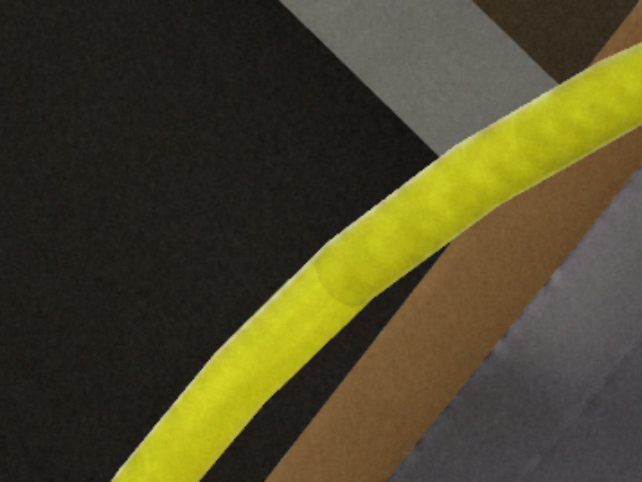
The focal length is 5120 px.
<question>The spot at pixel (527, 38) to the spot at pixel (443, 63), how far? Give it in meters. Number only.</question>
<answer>0.52</answer>
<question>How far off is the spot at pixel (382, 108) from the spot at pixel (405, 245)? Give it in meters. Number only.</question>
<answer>1.12</answer>
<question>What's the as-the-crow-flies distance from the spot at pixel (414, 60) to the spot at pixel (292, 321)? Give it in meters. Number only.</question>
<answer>1.10</answer>
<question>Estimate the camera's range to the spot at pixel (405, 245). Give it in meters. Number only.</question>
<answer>0.56</answer>
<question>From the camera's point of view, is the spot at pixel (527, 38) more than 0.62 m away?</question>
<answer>Yep.</answer>
